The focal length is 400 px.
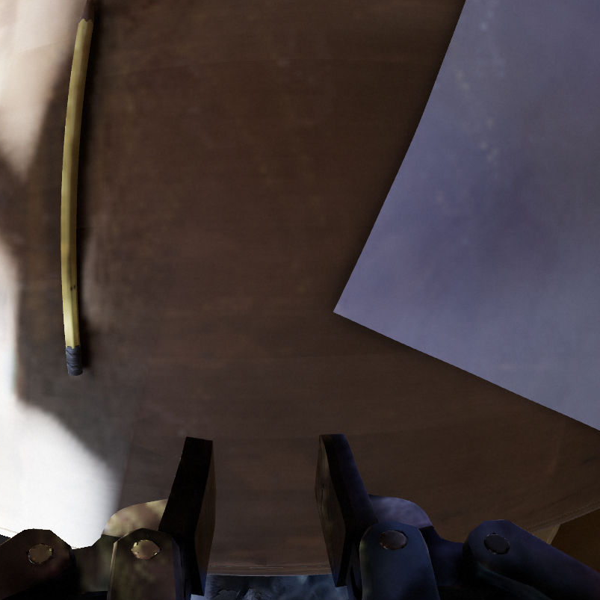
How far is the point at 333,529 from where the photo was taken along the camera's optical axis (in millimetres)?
78

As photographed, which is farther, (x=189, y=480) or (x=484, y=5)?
(x=484, y=5)

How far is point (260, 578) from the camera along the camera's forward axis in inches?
10.40

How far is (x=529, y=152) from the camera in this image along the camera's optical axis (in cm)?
15.1

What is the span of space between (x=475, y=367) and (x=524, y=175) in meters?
0.091

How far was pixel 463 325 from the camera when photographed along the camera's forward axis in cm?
17.0

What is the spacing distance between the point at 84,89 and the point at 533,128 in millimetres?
200

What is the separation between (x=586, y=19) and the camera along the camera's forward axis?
0.135 meters

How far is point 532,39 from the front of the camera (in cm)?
13.9

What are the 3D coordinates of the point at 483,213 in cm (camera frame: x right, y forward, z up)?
(8.0, 15.7, 3.6)

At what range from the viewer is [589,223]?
0.533 ft

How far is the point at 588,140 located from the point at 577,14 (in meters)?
0.071

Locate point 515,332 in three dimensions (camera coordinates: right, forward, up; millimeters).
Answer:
(105, 173, -17)

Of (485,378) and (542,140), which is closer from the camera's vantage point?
(542,140)

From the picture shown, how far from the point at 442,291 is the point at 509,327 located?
0.143 feet

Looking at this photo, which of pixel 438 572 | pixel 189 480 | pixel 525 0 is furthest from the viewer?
pixel 525 0

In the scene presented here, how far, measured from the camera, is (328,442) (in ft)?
0.321
